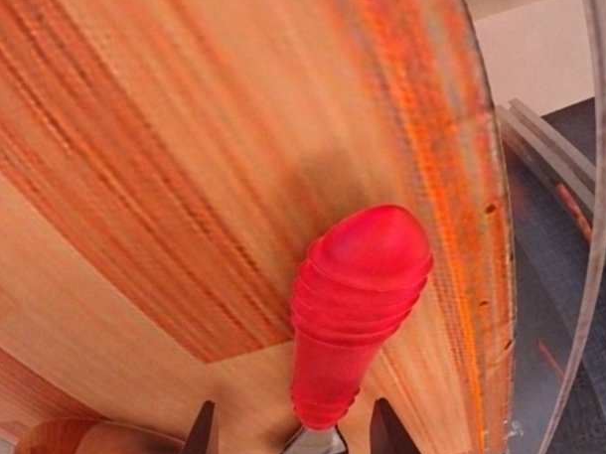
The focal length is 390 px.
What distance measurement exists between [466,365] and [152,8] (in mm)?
115

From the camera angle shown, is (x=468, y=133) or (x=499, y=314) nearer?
(x=468, y=133)

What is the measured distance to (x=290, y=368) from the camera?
99 millimetres

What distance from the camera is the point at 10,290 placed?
0.076 metres

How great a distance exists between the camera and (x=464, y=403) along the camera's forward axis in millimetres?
123

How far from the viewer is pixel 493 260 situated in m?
0.078

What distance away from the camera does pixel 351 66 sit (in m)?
0.052

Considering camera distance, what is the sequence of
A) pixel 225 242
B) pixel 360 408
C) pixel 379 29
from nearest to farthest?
pixel 379 29
pixel 225 242
pixel 360 408

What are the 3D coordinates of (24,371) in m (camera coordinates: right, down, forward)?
(-0.092, 0.046, 0.101)

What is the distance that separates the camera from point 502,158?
0.204 feet

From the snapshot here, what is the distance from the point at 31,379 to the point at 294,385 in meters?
0.092

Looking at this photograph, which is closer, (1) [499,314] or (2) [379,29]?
(2) [379,29]

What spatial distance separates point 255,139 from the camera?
59 mm

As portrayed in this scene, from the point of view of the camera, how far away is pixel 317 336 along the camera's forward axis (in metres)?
0.073

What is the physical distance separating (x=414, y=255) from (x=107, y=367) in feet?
0.301

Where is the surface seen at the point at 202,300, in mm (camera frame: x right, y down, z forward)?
(-22, 16, 81)

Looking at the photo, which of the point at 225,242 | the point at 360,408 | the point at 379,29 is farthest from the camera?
the point at 360,408

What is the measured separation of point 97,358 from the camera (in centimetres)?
9.5

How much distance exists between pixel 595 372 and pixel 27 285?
1.166ft

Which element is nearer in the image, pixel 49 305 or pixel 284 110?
pixel 284 110

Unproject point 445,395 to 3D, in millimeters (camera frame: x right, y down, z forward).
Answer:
(49, 55, 117)
